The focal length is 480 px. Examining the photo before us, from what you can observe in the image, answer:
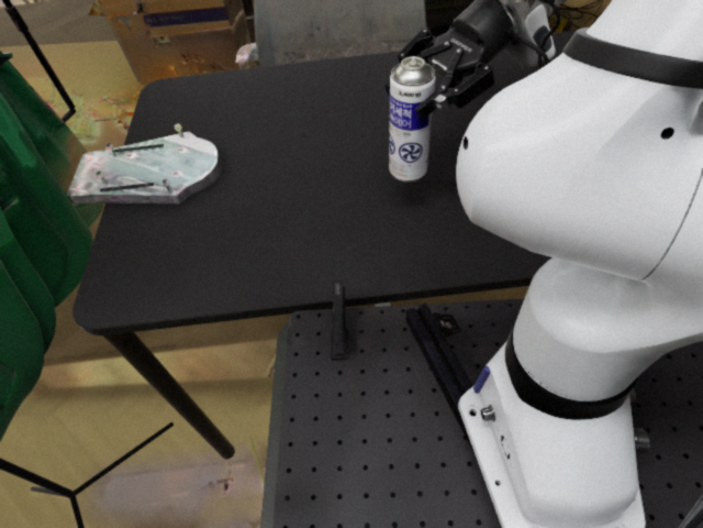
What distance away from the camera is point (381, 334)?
665 mm

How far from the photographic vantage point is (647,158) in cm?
24.5

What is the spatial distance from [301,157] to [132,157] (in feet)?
1.081

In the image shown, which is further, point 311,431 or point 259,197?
point 259,197

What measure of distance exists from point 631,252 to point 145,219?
0.795 meters

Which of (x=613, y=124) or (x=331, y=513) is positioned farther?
(x=331, y=513)

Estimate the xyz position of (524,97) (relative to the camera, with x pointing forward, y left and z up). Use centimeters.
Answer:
(27.8, -10.0, 9.6)

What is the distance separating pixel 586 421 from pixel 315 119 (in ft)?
2.554

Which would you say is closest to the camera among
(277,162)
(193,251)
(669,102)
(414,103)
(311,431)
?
(669,102)

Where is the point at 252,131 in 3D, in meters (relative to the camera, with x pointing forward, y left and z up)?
(0.997, 0.206, 0.274)

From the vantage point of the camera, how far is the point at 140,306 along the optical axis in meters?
0.747

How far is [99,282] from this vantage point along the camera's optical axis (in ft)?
2.565

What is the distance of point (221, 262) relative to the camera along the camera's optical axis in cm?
78.9

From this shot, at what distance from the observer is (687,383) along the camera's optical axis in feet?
1.935

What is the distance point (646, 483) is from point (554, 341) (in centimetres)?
28.6

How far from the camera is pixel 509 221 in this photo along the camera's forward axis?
0.296m

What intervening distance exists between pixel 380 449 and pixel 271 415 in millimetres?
148

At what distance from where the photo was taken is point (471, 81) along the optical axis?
61.7cm

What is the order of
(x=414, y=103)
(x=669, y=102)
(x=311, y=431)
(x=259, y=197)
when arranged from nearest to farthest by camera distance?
(x=669, y=102) → (x=311, y=431) → (x=414, y=103) → (x=259, y=197)

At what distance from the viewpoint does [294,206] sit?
0.855 metres

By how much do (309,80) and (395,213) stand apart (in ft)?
1.511

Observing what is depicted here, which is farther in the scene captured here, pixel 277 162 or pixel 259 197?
pixel 277 162

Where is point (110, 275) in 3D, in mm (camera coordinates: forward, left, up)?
(789, 395, -19)
